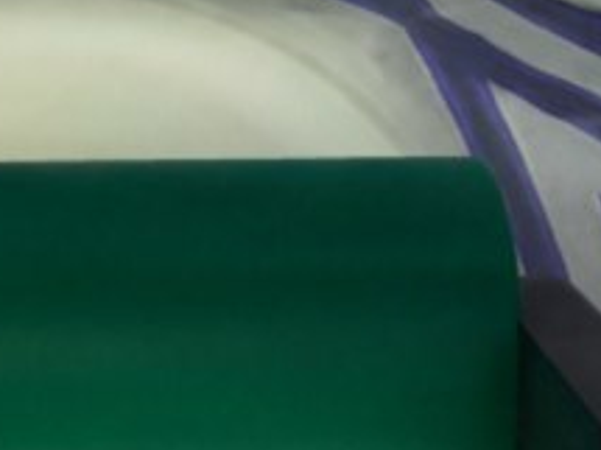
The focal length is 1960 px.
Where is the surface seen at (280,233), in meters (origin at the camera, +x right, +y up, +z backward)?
(-0.001, -0.001, -0.129)

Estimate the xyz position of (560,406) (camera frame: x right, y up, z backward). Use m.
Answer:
(0.015, -0.011, -0.116)

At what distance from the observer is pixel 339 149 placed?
18.8 cm

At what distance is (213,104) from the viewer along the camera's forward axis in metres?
0.186

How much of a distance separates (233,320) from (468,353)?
15 mm

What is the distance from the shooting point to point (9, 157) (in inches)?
7.29

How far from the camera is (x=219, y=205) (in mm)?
131

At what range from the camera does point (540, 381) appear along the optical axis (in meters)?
0.121

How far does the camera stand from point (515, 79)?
0.553 ft

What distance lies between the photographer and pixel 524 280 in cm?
13.8

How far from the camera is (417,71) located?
7.05 inches
